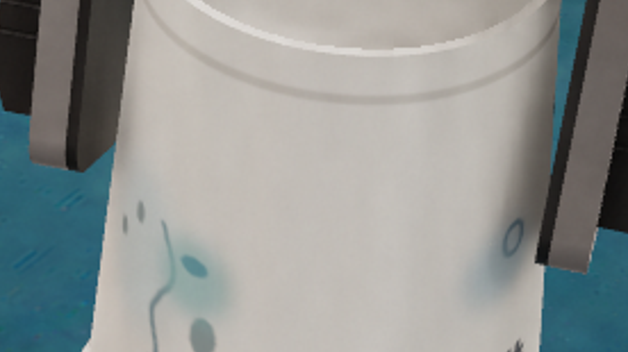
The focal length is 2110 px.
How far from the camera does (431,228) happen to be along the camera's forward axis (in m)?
0.261

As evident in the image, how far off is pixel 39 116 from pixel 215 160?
0.028m

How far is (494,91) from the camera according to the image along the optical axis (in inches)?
10.04

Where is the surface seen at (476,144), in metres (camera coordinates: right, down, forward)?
(0.020, -0.004, 0.258)

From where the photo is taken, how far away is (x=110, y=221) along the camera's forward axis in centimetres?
28.7

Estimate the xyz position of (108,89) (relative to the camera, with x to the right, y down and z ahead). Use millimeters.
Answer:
(-28, -12, 282)

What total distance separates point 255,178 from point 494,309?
1.59 inches

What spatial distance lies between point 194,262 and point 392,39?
3.8cm

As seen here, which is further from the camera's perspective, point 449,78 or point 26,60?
point 26,60

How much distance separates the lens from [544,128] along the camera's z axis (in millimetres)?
271

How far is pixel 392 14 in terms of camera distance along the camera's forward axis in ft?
0.863

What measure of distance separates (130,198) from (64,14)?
0.086ft

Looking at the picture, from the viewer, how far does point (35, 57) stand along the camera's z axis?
0.274 m

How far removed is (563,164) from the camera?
26.0 cm

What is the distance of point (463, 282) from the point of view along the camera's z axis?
0.269m

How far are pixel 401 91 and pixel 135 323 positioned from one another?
0.186ft

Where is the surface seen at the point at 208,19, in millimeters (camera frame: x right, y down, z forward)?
(-12, -19, 250)

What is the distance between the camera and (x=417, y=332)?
0.270 metres

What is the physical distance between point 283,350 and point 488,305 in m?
0.028
